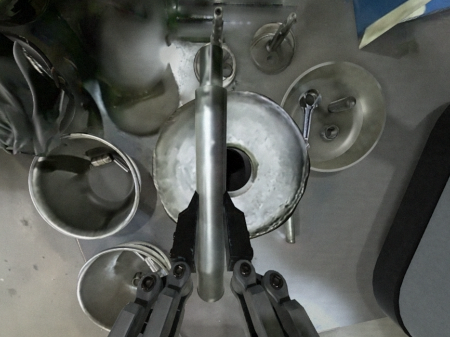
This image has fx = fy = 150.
Input: How should I move, left or right, to get my gripper in line with the steel bowl at (82, 200)?
Output: left
Input: What's the approach distance from the fingertips to the steel bowl at (82, 200)? No need to be exact.
Output: 15 centimeters
Input: For alignment with the short metal cylinder at (102, 158), would you move the gripper left or right?
Output: left
Input: Say whether the arm needs to shift left or right to align with the grey rag at (19, 104).
Output: left
Input: How far past the fingertips, in the pointing direction, is the short metal cylinder at (102, 158)? No need to be exact.
Output: 19 centimeters
Input: What depth would a depth sensor at the camera report for the grey rag at (19, 104)? No need to be exact.
Output: 27 centimeters
